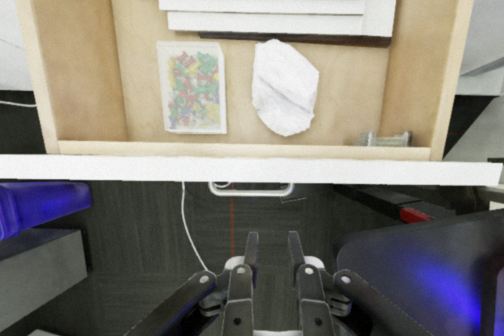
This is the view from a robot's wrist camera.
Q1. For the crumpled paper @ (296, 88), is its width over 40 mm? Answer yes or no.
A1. yes

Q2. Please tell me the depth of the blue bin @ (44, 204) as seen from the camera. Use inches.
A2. 28.8 in

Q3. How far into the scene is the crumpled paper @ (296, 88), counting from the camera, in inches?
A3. 7.1 in

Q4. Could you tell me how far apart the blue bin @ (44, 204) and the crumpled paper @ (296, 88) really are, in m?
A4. 1.132 m

